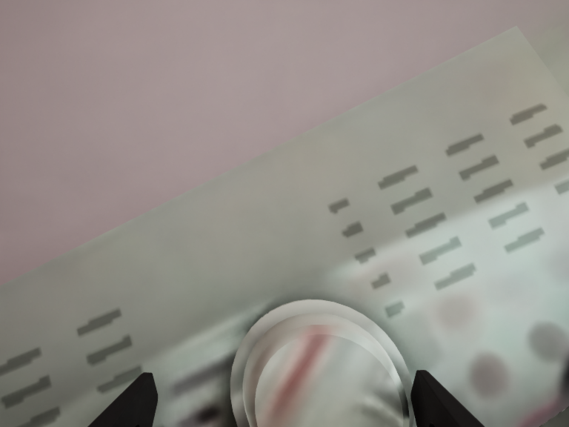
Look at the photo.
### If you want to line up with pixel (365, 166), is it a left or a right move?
Pixel (365, 166)? right.

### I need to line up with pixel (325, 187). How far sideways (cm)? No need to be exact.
2 cm right or so.

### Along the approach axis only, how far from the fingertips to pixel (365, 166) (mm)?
About 74 mm, forward only.

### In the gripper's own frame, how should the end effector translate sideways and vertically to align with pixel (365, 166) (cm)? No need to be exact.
Go 4 cm right and 5 cm up.

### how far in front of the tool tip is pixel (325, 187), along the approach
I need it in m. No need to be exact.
Still 0.07 m.

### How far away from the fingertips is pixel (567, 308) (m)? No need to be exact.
0.13 m, roughly.

